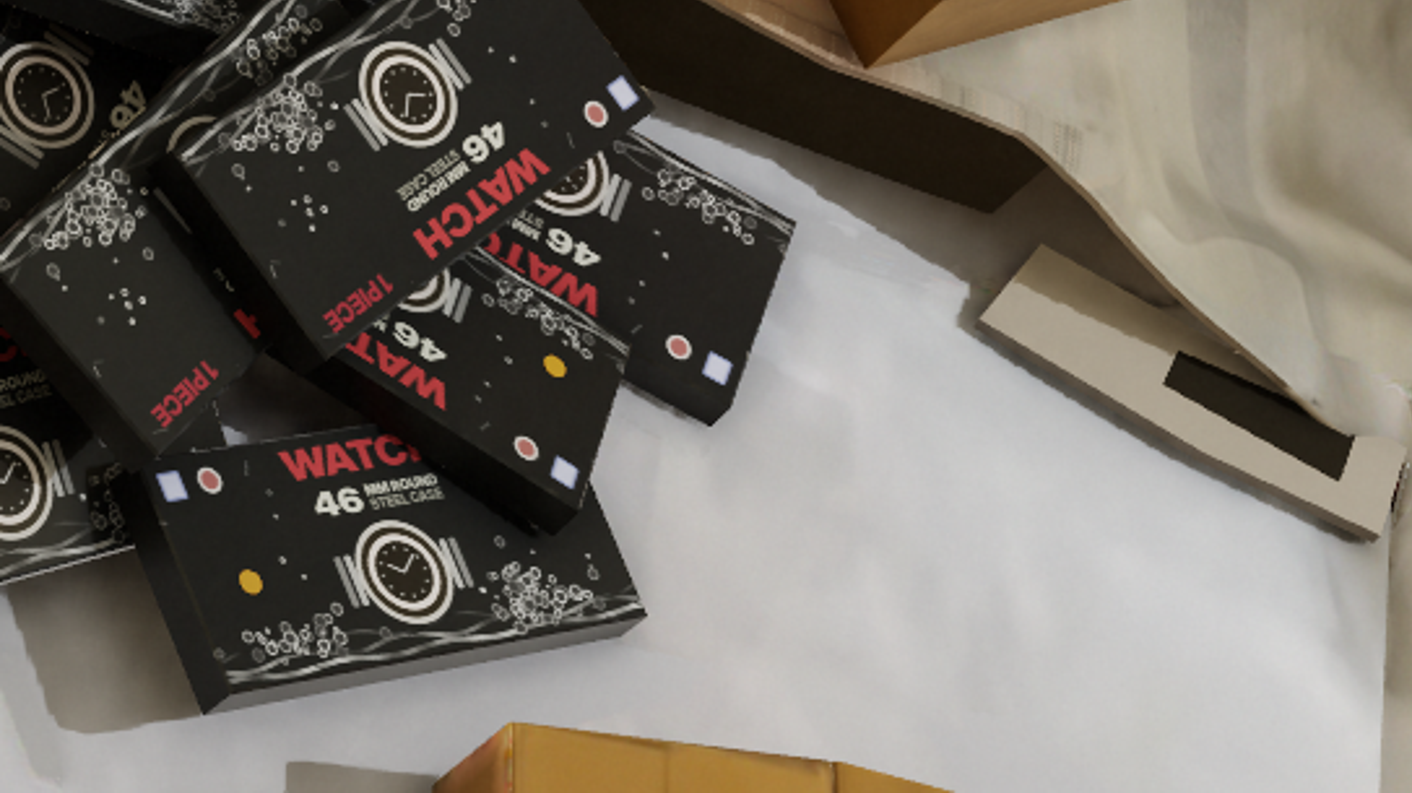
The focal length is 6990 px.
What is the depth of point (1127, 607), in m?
2.439
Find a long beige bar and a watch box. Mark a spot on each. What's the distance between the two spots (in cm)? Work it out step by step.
Long beige bar: at (1265, 448), depth ≈ 247.0 cm
Watch box: at (393, 154), depth ≈ 227.3 cm
Difference in the image plane ≈ 30.9 cm
Depth difference = 247.0 − 227.3 = 19.7 cm
Distance = √(difference in the image plane² + depth difference²) = √(30.9² + 19.7²) = 36.6 cm
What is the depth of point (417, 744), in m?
2.282
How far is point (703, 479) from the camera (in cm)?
238.5
